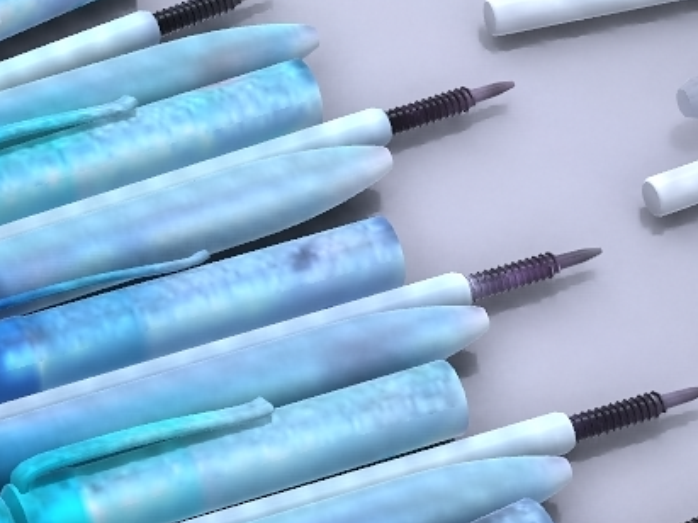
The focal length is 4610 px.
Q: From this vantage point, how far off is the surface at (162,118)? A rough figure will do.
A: 0.67 metres
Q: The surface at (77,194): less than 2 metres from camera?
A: yes
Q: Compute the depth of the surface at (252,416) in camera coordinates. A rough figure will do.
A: 0.63 metres
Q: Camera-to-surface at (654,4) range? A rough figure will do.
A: 0.71 metres
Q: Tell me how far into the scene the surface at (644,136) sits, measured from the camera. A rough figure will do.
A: 0.69 metres
